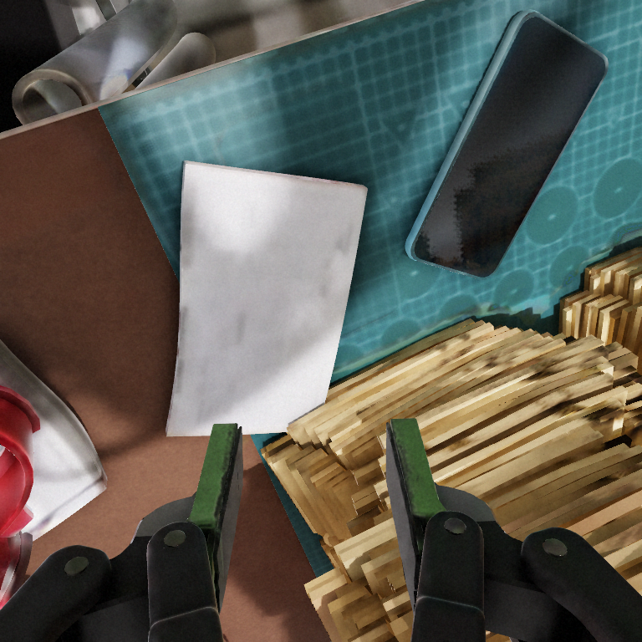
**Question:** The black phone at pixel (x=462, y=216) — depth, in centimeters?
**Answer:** 37.3 centimeters

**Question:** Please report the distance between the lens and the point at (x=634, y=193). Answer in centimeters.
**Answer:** 42.6 centimeters

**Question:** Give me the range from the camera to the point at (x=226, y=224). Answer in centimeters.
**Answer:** 32.0 centimeters

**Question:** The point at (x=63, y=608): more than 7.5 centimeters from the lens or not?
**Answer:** yes

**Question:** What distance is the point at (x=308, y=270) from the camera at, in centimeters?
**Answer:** 35.1 centimeters

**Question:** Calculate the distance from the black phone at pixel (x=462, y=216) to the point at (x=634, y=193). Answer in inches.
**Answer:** 6.4 inches

